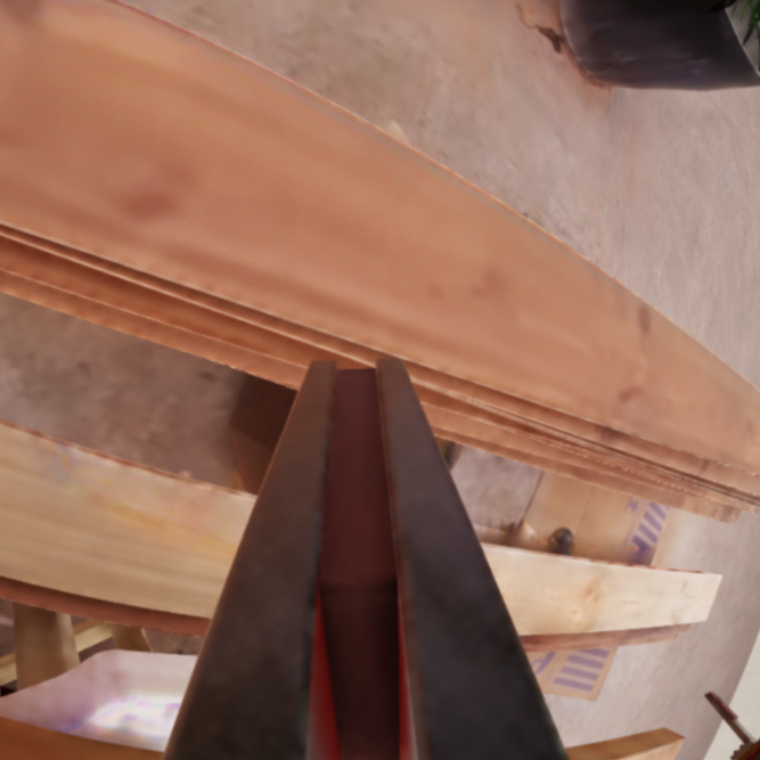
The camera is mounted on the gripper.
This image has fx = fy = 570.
How far do the fingertips need to slide left or right to match up with point <316, 268>? I need it in metres. Count left as positive. -> 0.014
Can you tell how far point <316, 268> is from the camera? I need it in metres. -> 0.189
left or right for point <211, 49> -> left
